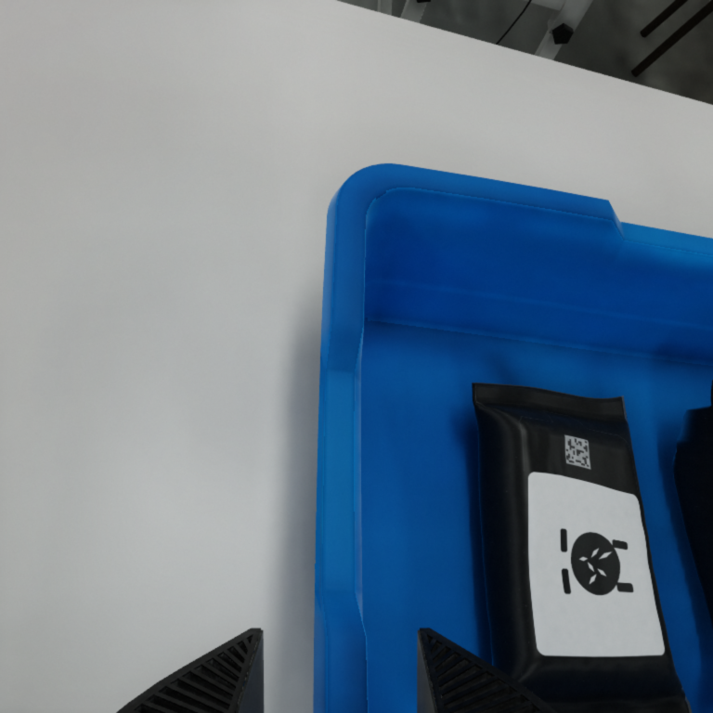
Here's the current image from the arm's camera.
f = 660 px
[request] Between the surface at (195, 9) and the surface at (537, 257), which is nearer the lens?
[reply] the surface at (537, 257)
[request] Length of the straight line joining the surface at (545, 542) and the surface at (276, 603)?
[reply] about 102 millimeters
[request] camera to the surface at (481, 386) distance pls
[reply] about 275 millimeters
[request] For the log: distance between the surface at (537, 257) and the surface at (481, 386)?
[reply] about 60 millimeters
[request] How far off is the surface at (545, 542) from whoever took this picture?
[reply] about 246 millimeters
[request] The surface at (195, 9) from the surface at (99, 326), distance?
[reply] about 203 millimeters
